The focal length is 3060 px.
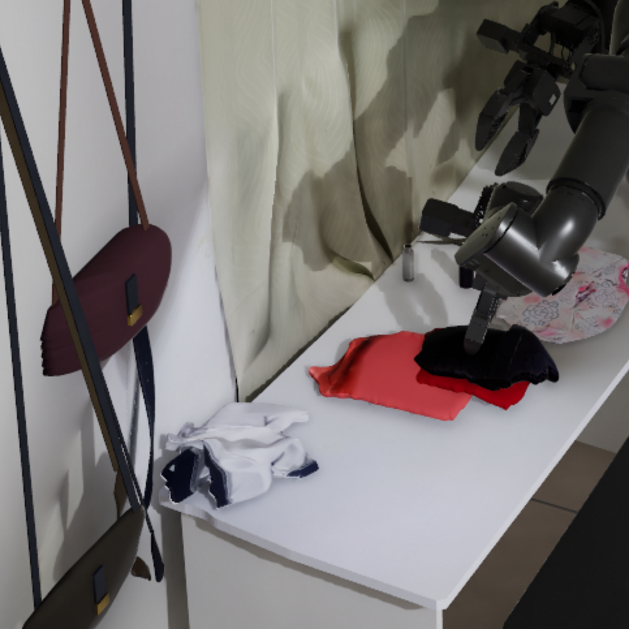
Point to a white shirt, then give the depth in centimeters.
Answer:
(240, 468), 432.8 centimeters

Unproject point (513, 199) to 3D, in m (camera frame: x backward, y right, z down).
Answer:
(-4.195, 0.274, -0.158)

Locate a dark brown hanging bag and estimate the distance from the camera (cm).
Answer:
[70, 625], 406.1 cm

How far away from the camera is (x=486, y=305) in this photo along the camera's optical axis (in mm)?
4387

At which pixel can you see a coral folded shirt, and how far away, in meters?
(370, 375), 4.493 meters

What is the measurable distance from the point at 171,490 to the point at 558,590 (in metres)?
0.801

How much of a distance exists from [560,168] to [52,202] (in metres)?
0.666

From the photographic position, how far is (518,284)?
4.067 m

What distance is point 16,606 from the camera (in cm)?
411.5

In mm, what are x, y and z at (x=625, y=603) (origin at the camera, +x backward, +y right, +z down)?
(-4784, 487, 453)

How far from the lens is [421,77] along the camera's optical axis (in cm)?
476.1

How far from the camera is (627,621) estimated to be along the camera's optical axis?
15.582ft

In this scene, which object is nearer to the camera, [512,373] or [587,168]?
[587,168]

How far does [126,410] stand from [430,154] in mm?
846

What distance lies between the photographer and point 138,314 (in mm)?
4045

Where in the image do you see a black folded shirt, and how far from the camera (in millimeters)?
(440, 354), 4489 millimeters

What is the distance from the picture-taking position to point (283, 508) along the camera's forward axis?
429.9cm

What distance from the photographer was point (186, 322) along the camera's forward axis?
14.170 feet

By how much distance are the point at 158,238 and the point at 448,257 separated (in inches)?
31.98
